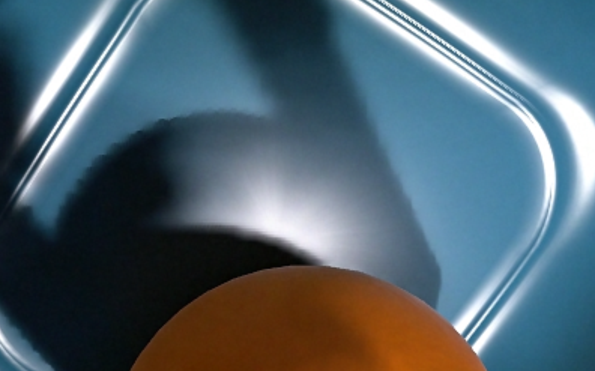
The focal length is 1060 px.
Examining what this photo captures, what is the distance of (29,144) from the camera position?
0.501 feet

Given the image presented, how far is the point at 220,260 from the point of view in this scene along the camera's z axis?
0.166m

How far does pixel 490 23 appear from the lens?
0.528 ft

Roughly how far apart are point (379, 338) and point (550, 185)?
5.6 cm

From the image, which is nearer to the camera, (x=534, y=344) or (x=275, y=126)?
(x=275, y=126)

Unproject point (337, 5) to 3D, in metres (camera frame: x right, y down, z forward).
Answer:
(0.006, -0.026, 0.156)

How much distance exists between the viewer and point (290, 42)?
0.156m

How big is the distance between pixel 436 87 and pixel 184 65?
0.039 meters

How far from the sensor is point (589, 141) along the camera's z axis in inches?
6.79

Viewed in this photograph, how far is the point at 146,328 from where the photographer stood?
16.7 cm

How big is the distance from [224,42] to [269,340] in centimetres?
4.7

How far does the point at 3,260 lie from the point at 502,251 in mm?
81

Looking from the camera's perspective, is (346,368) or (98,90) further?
(98,90)

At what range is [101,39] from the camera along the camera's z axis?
0.150 meters

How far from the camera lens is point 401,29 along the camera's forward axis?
6.27 inches

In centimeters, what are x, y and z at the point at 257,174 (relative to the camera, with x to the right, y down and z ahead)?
(-0.6, -0.2, 16.2)

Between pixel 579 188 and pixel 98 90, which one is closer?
pixel 98 90

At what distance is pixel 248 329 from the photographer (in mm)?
133

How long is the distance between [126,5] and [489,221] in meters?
0.068

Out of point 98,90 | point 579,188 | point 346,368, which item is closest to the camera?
point 346,368

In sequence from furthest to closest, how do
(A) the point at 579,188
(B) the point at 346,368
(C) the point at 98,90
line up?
(A) the point at 579,188, (C) the point at 98,90, (B) the point at 346,368

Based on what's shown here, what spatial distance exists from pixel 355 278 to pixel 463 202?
3.5cm

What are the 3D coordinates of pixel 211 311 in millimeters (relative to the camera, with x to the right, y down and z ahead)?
(-11, 17, 139)
